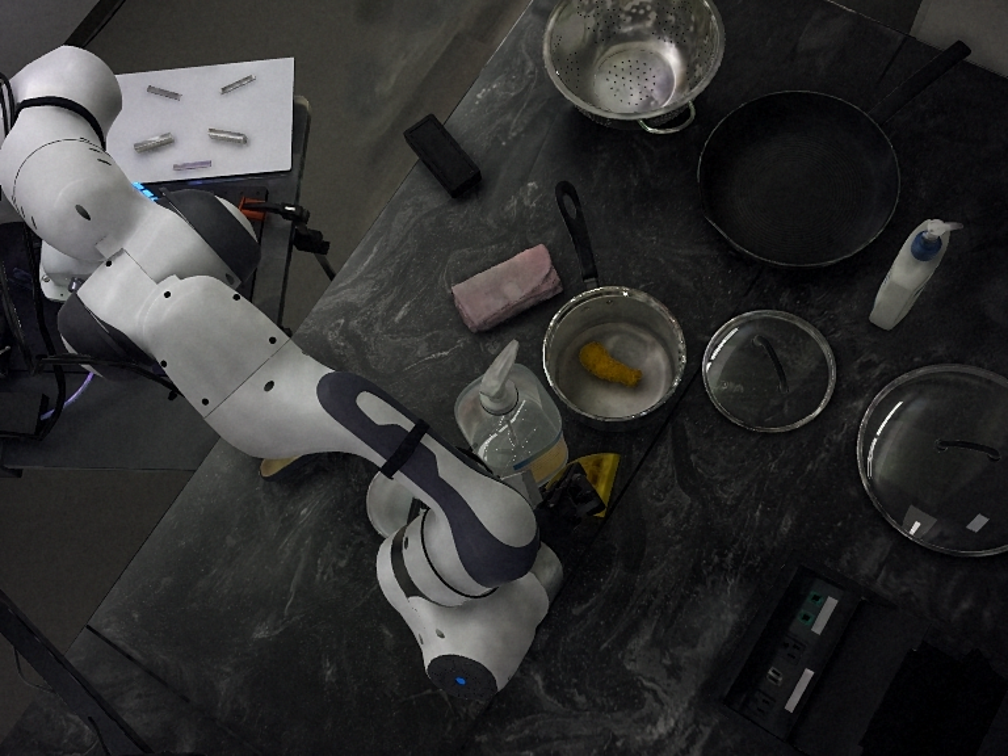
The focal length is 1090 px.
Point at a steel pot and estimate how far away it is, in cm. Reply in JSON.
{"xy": [601, 320], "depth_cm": 145.2}
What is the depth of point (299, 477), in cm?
144.6
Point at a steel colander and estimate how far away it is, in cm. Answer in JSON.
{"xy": [651, 54], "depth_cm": 158.1}
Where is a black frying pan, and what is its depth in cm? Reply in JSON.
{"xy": [802, 176], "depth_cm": 150.2}
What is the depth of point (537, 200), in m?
1.540
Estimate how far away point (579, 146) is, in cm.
156.1
